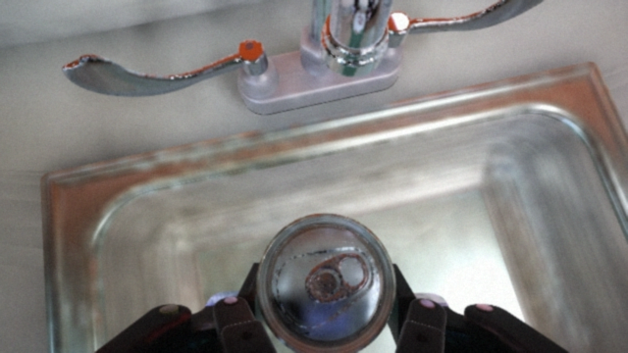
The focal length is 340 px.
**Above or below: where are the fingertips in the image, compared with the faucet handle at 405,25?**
below

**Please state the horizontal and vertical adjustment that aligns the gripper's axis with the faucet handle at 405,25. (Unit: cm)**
right 5.8, then up 14.6

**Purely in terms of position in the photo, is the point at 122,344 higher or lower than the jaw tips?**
lower

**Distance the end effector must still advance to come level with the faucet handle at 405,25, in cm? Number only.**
8.1

